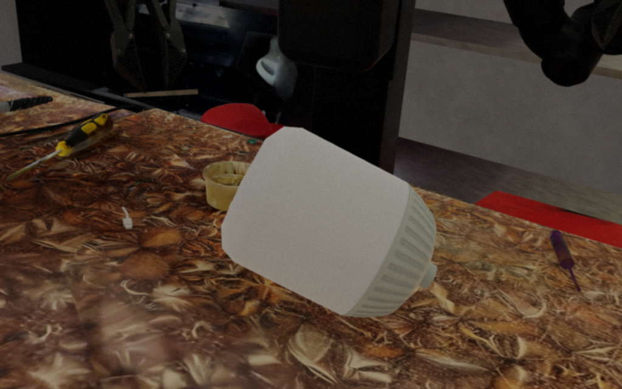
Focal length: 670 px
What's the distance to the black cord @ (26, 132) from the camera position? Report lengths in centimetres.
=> 98.5 cm
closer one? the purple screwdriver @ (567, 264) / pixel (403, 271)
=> pixel (403, 271)
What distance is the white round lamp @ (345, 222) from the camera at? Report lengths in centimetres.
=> 51.0 cm
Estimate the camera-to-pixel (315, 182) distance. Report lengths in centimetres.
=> 51.2 cm
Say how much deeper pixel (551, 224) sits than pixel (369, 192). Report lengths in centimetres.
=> 101.2 cm
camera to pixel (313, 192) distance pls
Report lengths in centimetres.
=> 51.0 cm
